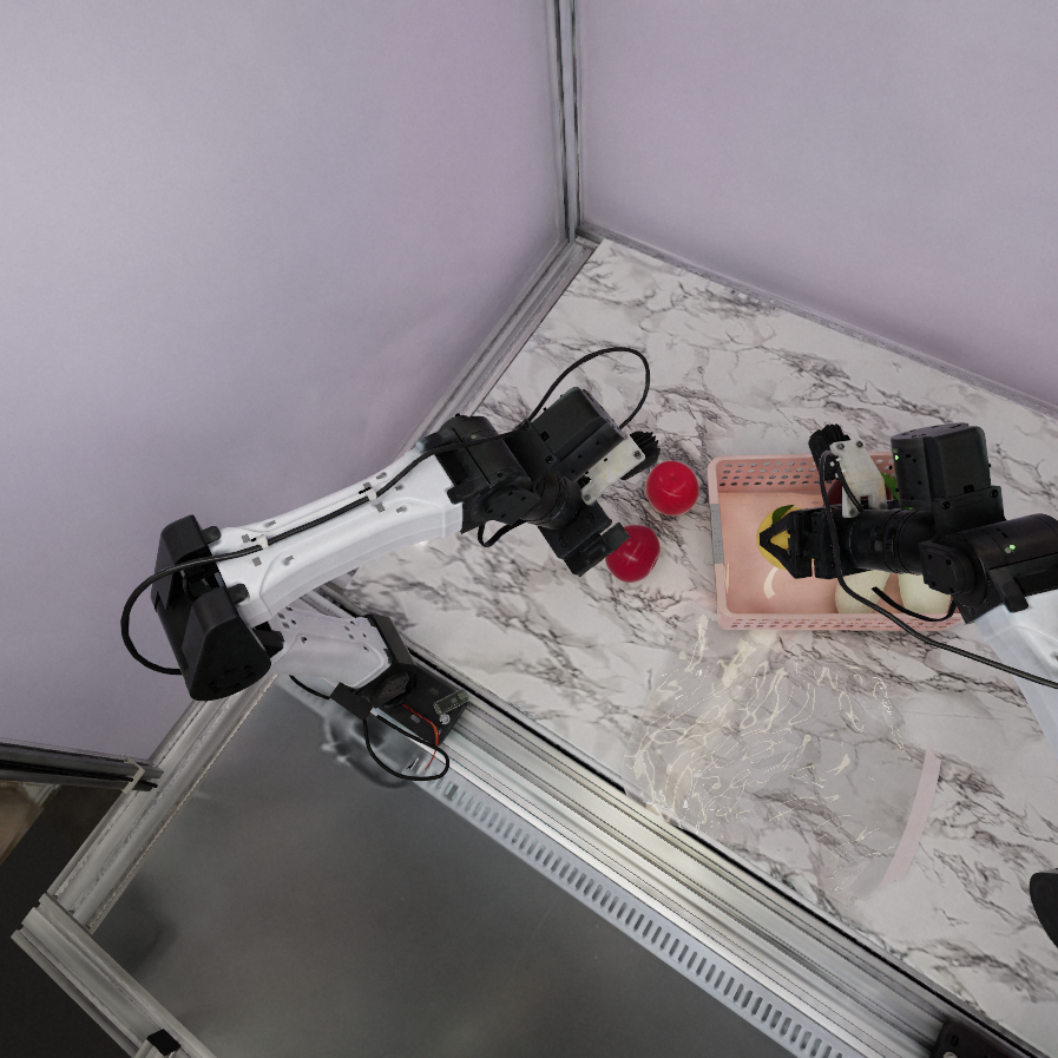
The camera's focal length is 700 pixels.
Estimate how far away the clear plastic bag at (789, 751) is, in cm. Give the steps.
Actual size ≈ 24.6 cm
Endpoints: (750, 850), (827, 659)
Size in the image = √((827 − 750)² + (850 − 659)²) = 206 px
Distance = focal length × actual size ÷ size in the image = 700 × 24.6 ÷ 206 = 83.6 cm
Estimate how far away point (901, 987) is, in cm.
74.0
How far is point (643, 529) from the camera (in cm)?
87.6
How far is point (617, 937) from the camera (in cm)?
78.1
